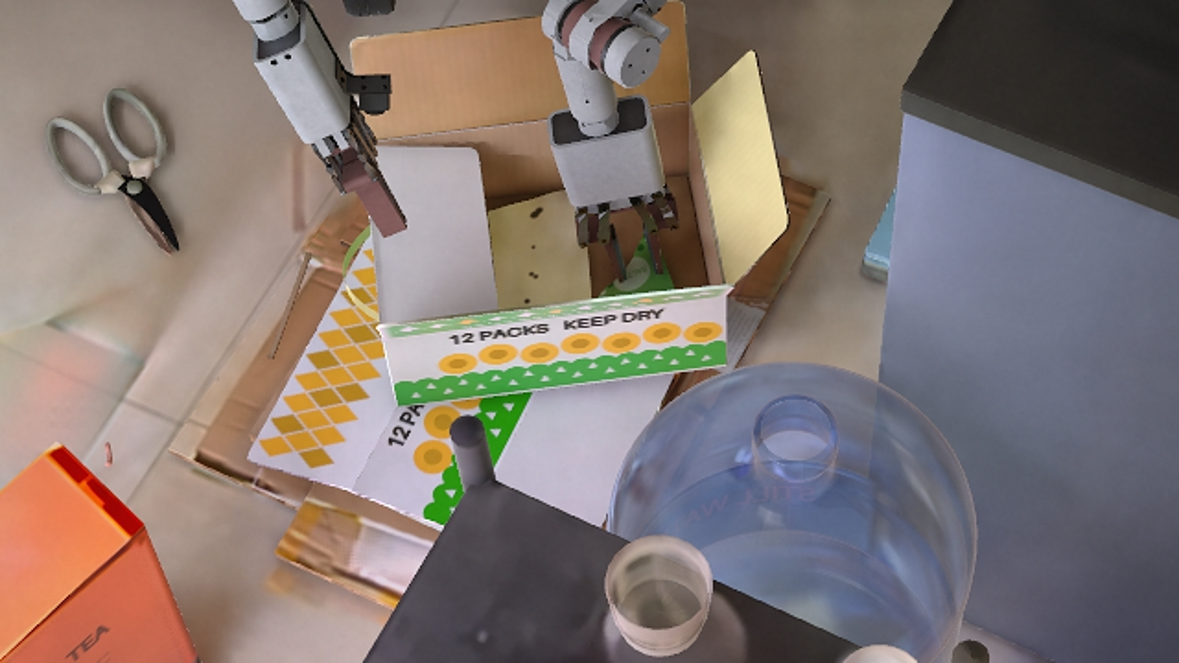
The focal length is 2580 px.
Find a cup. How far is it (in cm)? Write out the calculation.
Location: (665, 581)
Edge pixels: (659, 534), (659, 655)
Size in the image = 655 - 534 = 121 px
Actual size ~ 8.1 cm
Distance from the camera = focal length * actual size / size in the image = 2580 * 8.1 / 121 = 172.7 cm
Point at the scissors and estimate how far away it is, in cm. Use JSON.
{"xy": [135, 190], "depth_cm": 247.0}
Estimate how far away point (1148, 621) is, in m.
2.05
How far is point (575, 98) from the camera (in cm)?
211.4
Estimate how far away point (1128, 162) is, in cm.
159.9
